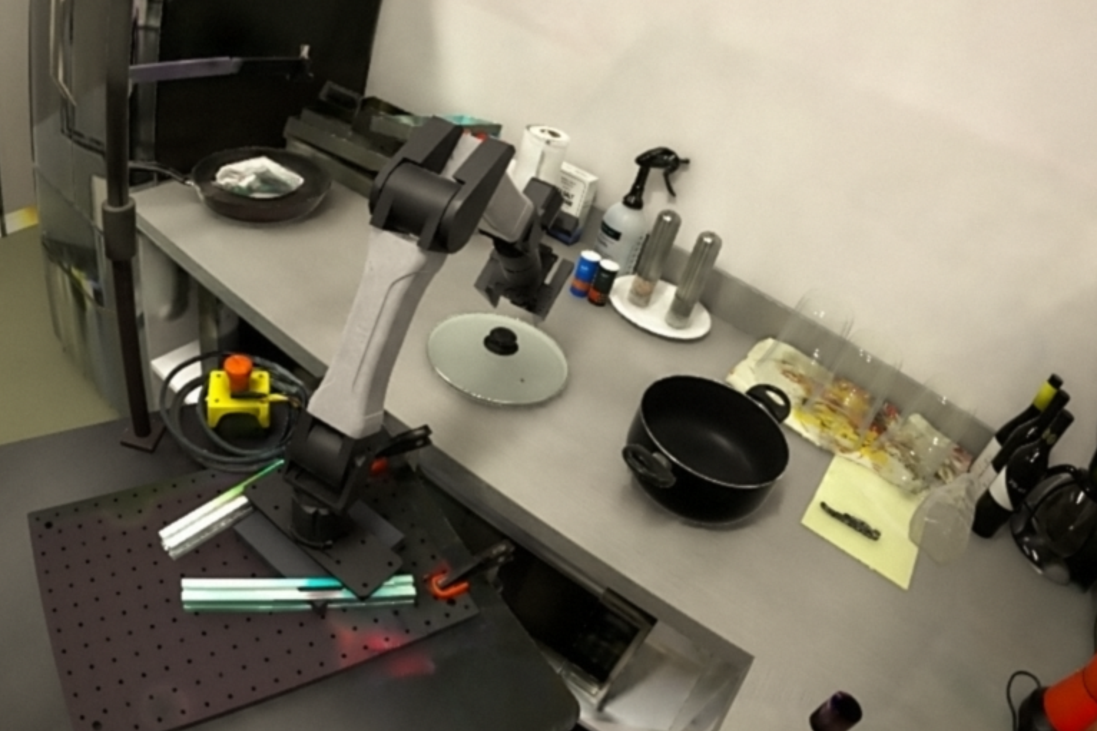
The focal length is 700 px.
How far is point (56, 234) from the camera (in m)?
1.66
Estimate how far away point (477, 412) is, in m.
1.06
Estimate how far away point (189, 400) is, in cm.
142.8
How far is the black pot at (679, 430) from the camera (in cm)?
108.0
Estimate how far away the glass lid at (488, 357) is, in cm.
116.8
